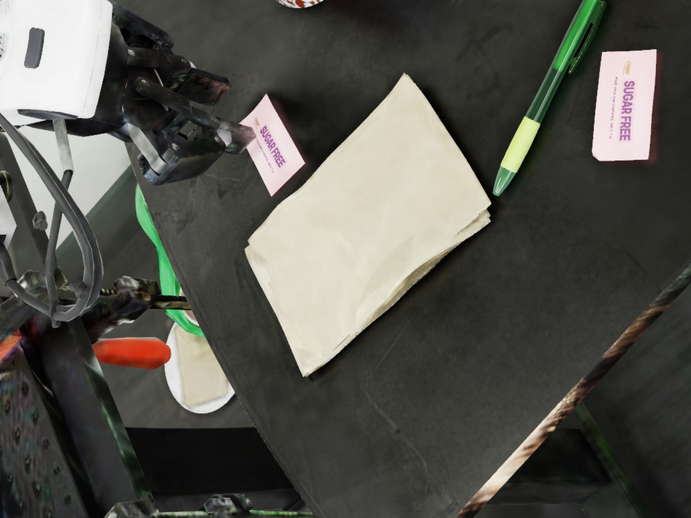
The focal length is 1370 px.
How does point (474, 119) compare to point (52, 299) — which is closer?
point (52, 299)

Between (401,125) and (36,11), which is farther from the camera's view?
(401,125)

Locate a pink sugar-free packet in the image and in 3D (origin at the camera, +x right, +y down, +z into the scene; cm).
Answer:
(276, 152), at (-4.6, -7.1, 91.3)

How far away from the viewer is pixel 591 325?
2.459ft

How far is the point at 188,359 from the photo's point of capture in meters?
2.323

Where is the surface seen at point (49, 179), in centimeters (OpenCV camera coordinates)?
(-14.5, -3.9, 66.8)

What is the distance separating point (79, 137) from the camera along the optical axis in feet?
7.171

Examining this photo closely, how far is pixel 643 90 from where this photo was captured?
29.30 inches

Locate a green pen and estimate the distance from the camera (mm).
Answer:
(517, 148), 782 mm

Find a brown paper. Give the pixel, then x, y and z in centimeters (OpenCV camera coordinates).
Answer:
(407, 139), at (3.8, -7.3, 83.9)

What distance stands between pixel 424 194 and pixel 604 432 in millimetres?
1087

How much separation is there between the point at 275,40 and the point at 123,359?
0.383 metres

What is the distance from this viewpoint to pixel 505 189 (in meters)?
0.797

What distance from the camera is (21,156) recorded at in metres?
2.157

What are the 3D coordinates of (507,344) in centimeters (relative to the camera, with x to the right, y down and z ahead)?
(9.3, 4.9, 78.3)

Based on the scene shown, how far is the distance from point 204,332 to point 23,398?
221mm

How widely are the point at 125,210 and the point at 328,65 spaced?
1.543m

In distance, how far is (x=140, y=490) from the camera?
3.320 feet

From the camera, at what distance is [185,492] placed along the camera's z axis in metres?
1.181

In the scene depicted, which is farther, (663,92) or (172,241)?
(172,241)
